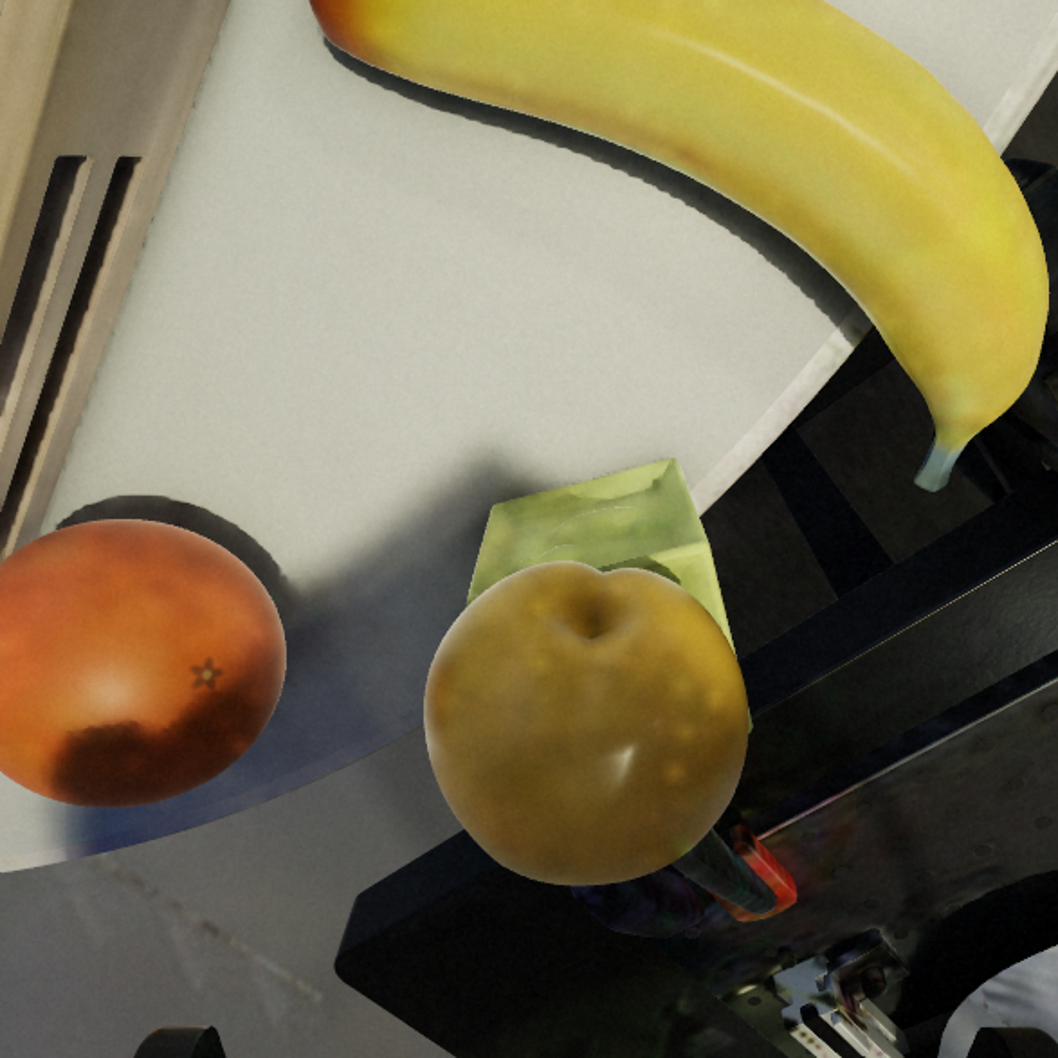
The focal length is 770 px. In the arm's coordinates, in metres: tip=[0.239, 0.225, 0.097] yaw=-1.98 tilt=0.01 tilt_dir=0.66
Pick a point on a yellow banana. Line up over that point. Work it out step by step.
Yellow banana: at (880, 191)
Going straight down, the gripper lands at: (593, 827)
Gap right in the picture ≈ 0.053 m
Gap up in the picture ≈ 0.087 m
Picture right, in the arm's axes = (cos(yaw), sin(yaw)) = (cos(-1.98), sin(-1.98)) = (-0.398, -0.917)
Picture up, in the arm's axes = (-sin(yaw), cos(yaw)) = (0.917, -0.398)
Move = gap right * picture right + gap up * picture up = 0.053 * (-0.398, -0.917) + 0.087 * (0.917, -0.398) = (0.059, -0.083) m
Goal = tip + move = (0.239, 0.225) + (0.059, -0.083) = (0.298, 0.142) m
Length of the move = sqrt(0.059^2 + (-0.083)^2) = 0.102 m
Lined up already (within 0.02 m)? 0.102 >= 0.02, so no
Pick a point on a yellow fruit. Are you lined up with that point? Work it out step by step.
Yellow fruit: at (586, 669)
Going straight down, the gripper lands at: (593, 827)
Gap right in the picture ≈ -0.001 m
Gap up in the picture ≈ 0.020 m
Picture right, in the arm's axes = (cos(yaw), sin(yaw)) = (cos(-1.98), sin(-1.98)) = (-0.398, -0.917)
Picture up, in the arm's axes = (-sin(yaw), cos(yaw)) = (0.917, -0.398)
Move = gap right * picture right + gap up * picture up = -0.001 * (-0.398, -0.917) + 0.020 * (0.917, -0.398) = (0.019, -0.007) m
Goal = tip + move = (0.239, 0.225) + (0.019, -0.007) = (0.258, 0.218) m
Length of the move = sqrt(0.019^2 + (-0.007)^2) = 0.02025 m
Lined up (within 0.02 m)? 0.02025 >= 0.02, so no
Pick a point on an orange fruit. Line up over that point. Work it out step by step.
Orange fruit: at (164, 646)
Going straight down, the gripper lands at: (593, 827)
Gap right in the picture ≈ -0.093 m
Gap up in the picture ≈ 0.000 m
Picture right, in the arm's axes = (cos(yaw), sin(yaw)) = (cos(-1.98), sin(-1.98)) = (-0.398, -0.917)
Picture up, in the arm's axes = (-sin(yaw), cos(yaw)) = (0.917, -0.398)
Move = gap right * picture right + gap up * picture up = -0.093 * (-0.398, -0.917) + 0.000 * (0.917, -0.398) = (0.037, 0.085) m
Goal = tip + move = (0.239, 0.225) + (0.037, 0.085) = (0.276, 0.310) m
Length of the move = sqrt(0.037^2 + 0.085^2) = 0.093 m
Lined up already (within 0.02 m)? 0.093 >= 0.02, so no
